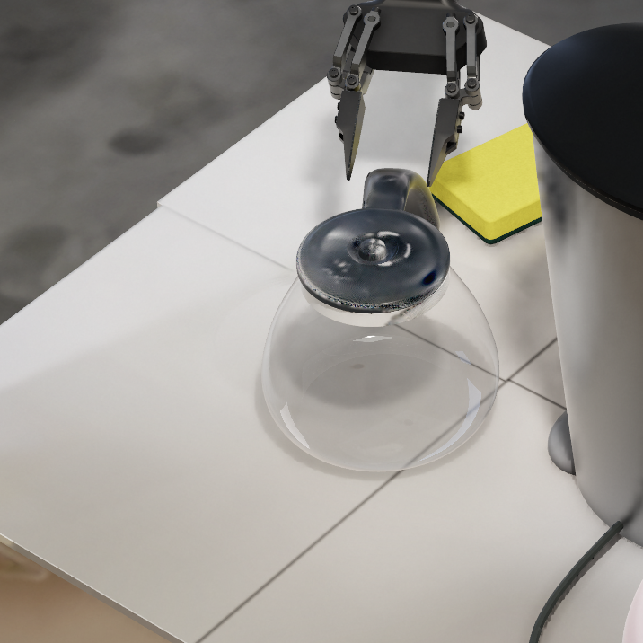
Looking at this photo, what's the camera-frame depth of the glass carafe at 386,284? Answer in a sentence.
That's 2.31m.
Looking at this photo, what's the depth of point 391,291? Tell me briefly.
Roughly 2.30m from the viewpoint.
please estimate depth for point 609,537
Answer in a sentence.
Point 609,537 sits about 2.30m away.
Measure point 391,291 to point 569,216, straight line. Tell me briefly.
approx 0.17m
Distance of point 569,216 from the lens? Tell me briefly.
Roughly 2.17m from the viewpoint.
